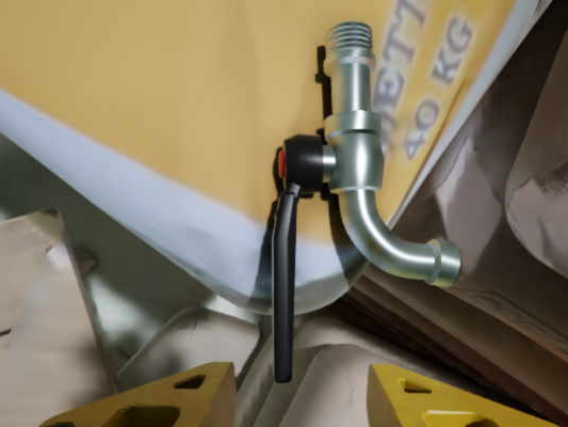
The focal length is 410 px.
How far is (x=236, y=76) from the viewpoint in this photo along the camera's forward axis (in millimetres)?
140

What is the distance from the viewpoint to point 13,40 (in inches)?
5.06

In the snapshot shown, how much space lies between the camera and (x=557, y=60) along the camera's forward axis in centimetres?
18.9

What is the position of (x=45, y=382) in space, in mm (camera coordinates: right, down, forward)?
(-280, 198, 484)

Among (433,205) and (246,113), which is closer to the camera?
(246,113)

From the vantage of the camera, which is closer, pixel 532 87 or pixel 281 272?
pixel 281 272

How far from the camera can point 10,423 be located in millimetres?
473

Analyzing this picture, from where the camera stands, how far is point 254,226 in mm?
139

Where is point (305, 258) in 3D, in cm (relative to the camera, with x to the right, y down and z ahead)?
(0.7, 1.6, 14.3)

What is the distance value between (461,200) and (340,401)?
0.207 m

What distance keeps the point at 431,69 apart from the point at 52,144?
0.140 m

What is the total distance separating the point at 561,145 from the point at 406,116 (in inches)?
2.41

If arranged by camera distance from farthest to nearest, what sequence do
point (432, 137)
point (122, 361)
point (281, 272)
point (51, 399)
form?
1. point (122, 361)
2. point (51, 399)
3. point (432, 137)
4. point (281, 272)

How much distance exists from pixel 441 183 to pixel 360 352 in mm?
207

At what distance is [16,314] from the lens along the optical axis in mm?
485

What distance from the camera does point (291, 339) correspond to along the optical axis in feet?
0.406

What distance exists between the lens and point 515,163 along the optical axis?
0.601 feet
